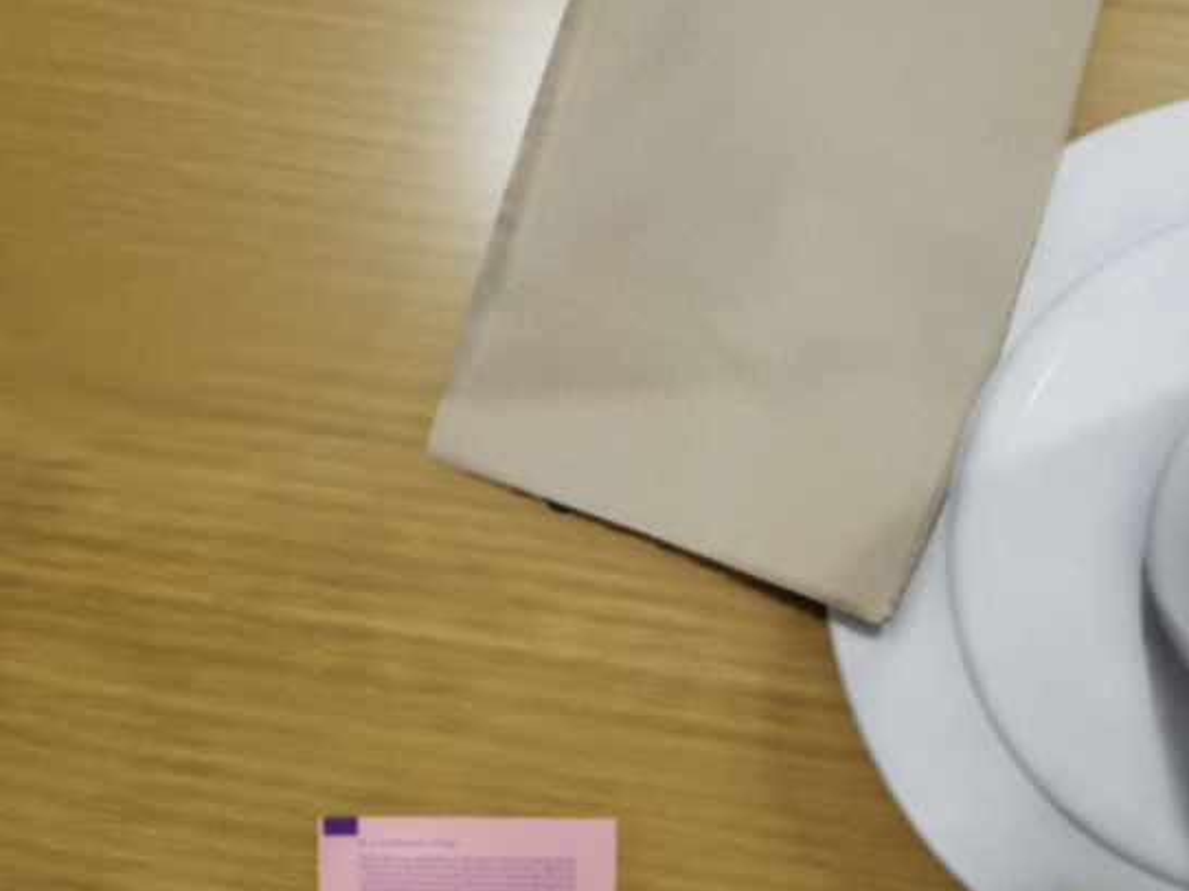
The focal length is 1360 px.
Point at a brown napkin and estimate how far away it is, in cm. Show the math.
Pixel: (907, 64)
Endpoints: (533, 107), (1028, 265)
Size in pixels = √((1028 - 533)² + (265 - 107)²) = 520 px
Real size ≈ 10.7 cm
Depth = focal length · real size / size in pixels = 1360 · 10.7 / 520 = 28.0 cm
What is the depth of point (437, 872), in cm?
27.7
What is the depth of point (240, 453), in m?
0.283
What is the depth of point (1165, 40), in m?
0.280
